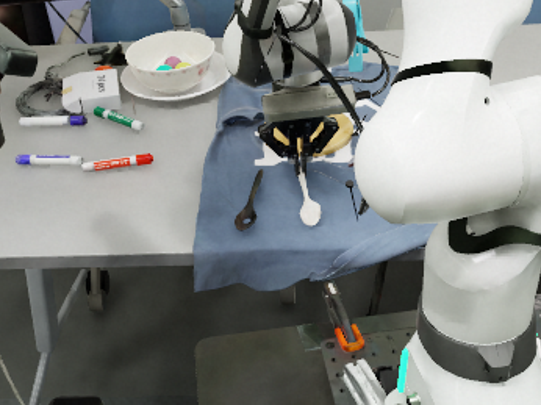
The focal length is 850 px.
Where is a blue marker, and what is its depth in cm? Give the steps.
Position in the image: (49, 160)
Edge pixels: (30, 160), (82, 160)
Span in pixels = 82 - 30 = 52 px
Real span ≈ 9.6 cm
Distance = focal length · real span / span in pixels = 850 · 9.6 / 52 = 156.9 cm
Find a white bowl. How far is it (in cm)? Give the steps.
Position in the image: (138, 57)
Edge pixels: (127, 61), (212, 61)
Span in pixels = 212 - 127 = 85 px
Real span ≈ 17.7 cm
Distance = focal length · real span / span in pixels = 850 · 17.7 / 85 = 177.0 cm
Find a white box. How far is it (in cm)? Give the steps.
Position in the image: (105, 93)
Edge pixels: (62, 95), (118, 88)
Span in pixels = √((118 - 62)² + (95 - 88)²) = 56 px
Real span ≈ 11.3 cm
Distance = focal length · real span / span in pixels = 850 · 11.3 / 56 = 171.5 cm
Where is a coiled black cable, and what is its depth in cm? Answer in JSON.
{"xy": [28, 113], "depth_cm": 164.7}
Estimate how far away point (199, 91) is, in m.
1.693
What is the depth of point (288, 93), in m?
1.234
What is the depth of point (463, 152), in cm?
69.5
